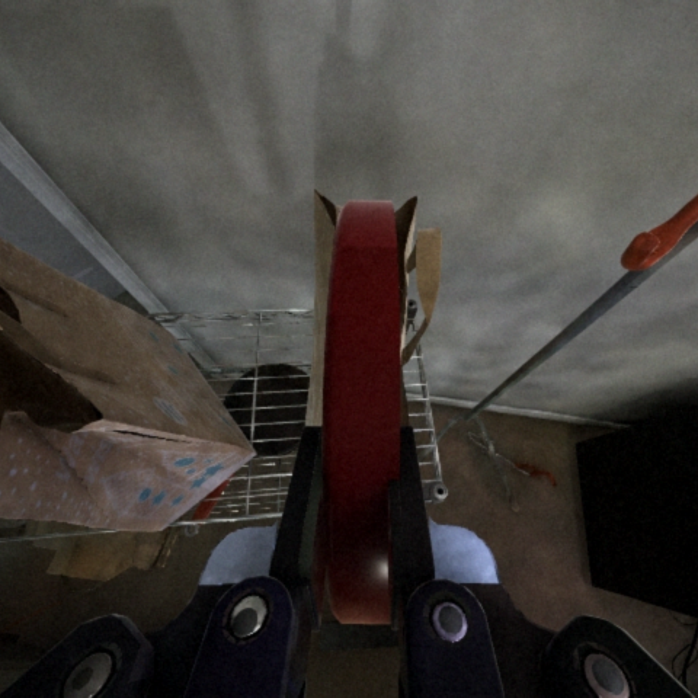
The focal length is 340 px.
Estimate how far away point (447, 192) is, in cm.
62.3
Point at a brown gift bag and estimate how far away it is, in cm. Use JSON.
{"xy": [111, 468], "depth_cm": 37.4}
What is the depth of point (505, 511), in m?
1.495
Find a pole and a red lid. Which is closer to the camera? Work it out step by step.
Pole: pixel (692, 221), depth ≈ 27.3 cm
Red lid: pixel (371, 431), depth ≈ 7.1 cm
Comparison: 7.1 < 27.3
Closer: red lid
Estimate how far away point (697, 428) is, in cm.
106.5
